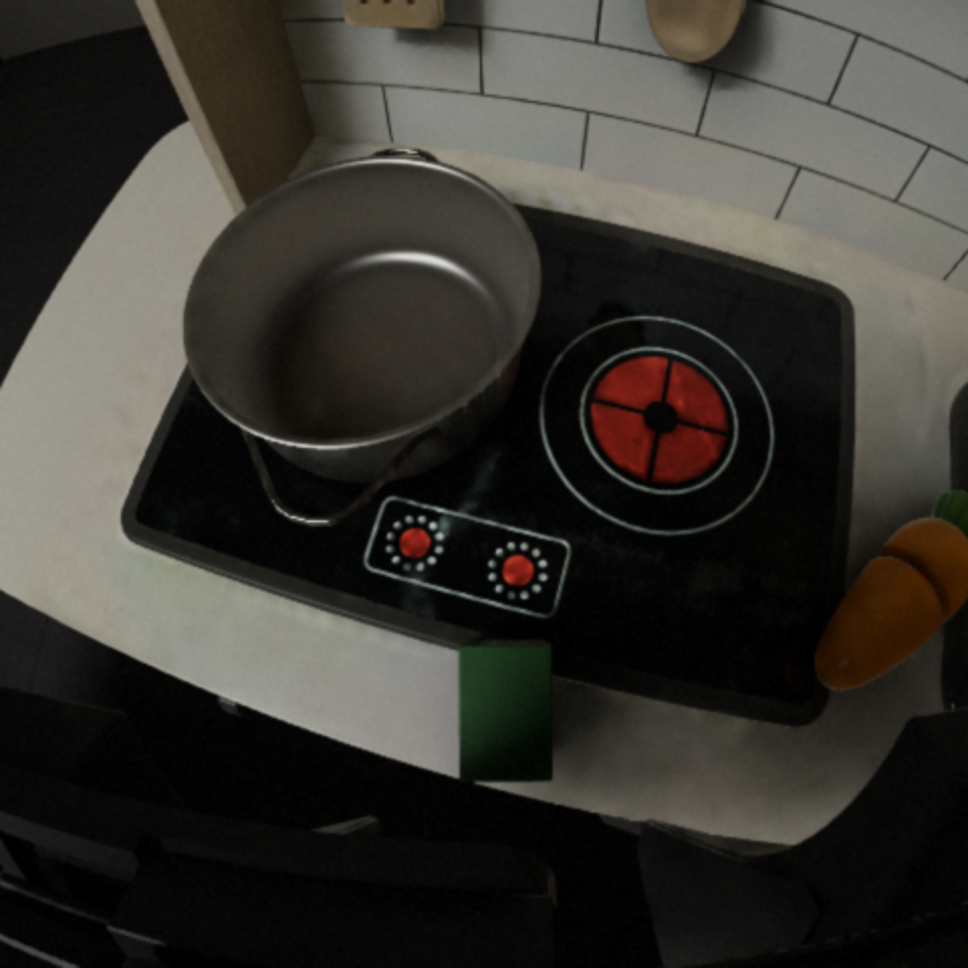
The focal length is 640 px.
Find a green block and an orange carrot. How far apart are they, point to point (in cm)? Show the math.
Green block: pixel (489, 710), depth ≈ 16.7 cm
Orange carrot: pixel (888, 616), depth ≈ 17.8 cm
Difference across the image ≈ 13.1 cm
Depth difference = 17.8 - 16.7 = 1.1 cm
Total distance = √(difference across the image² + depth difference²) = √(13.1² + 1.1²) = 13.1 cm
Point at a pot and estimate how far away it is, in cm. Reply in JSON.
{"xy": [386, 271], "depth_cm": 26.1}
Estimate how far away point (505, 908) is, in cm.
3.5
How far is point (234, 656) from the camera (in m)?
0.21
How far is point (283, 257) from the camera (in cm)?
24.0
